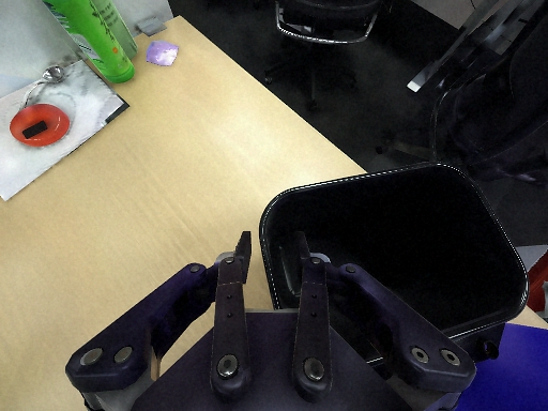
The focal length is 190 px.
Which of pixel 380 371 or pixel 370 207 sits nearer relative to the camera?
pixel 380 371

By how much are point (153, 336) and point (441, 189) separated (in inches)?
9.92

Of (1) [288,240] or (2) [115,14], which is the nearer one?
(1) [288,240]

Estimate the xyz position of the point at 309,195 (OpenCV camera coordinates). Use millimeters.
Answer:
(31, -9, 165)

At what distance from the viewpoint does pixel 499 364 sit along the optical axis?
140mm

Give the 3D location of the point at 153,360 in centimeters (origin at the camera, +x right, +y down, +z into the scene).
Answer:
(-4.7, 6.0, 7.5)

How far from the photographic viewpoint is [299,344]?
0.065 m

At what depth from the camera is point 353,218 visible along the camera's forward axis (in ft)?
1.005

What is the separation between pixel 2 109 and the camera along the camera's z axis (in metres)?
0.396

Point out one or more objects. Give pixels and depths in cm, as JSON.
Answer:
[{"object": "metal spoon", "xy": [55, 76], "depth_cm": 42.6}, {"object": "green bottle", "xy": [104, 44], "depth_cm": 36.9}, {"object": "purple wrapper", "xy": [158, 51], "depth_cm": 46.5}]

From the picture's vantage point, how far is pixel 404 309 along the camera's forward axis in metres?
0.082

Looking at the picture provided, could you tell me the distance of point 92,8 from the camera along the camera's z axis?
13.19 inches

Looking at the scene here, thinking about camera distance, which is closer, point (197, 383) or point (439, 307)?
point (197, 383)

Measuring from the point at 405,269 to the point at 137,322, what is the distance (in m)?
0.291

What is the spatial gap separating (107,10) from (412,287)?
27.85 inches

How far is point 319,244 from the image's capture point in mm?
301

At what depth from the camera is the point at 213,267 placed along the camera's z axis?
115 millimetres

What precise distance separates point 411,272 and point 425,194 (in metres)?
0.105
